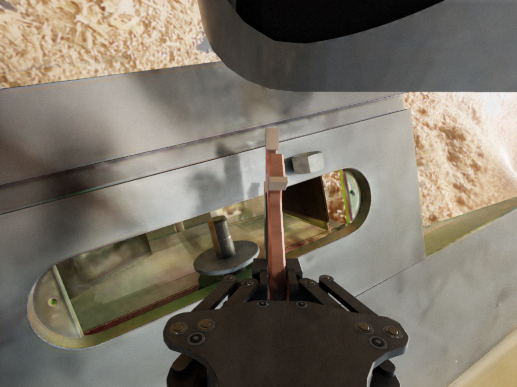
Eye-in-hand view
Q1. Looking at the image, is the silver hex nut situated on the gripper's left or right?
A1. right

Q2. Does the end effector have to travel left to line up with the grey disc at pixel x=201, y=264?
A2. yes

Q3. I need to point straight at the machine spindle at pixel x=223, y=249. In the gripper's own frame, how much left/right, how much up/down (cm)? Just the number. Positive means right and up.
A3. (-5.3, -6.8)

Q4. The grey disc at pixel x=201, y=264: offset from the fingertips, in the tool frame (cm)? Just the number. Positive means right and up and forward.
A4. (-8.0, -8.7, 16.4)

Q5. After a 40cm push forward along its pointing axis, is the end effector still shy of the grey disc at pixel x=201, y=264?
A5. no

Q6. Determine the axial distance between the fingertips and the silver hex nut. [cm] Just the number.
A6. 15.0

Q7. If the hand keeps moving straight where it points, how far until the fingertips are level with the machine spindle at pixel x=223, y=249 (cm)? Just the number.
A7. 16.7

